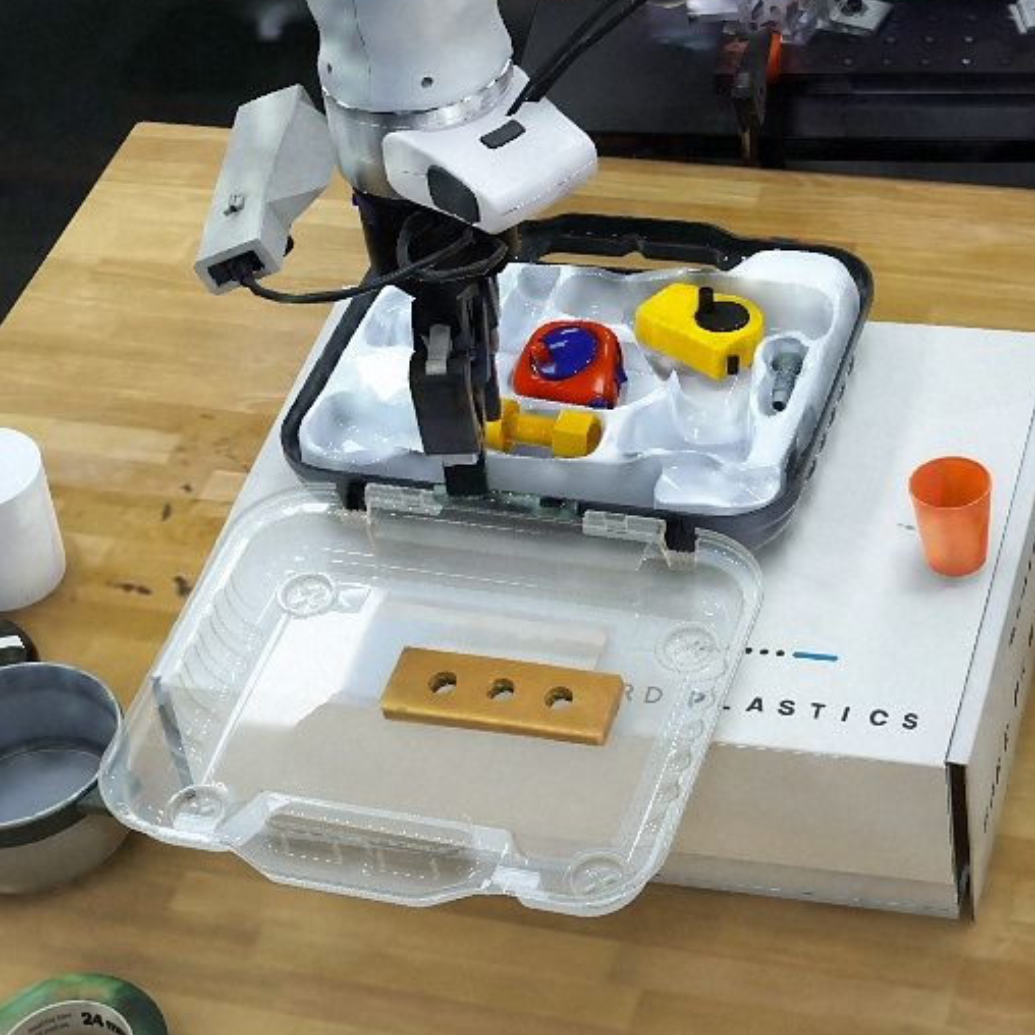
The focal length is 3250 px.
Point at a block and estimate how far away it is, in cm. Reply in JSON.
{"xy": [606, 689], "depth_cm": 159.2}
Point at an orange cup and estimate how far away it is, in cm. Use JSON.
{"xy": [952, 551], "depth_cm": 161.5}
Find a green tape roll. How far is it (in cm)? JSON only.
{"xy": [68, 995], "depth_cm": 163.6}
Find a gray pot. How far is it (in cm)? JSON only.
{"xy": [7, 756], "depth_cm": 180.4}
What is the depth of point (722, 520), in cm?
162.8
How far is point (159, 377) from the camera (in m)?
2.043
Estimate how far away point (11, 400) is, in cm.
205.0
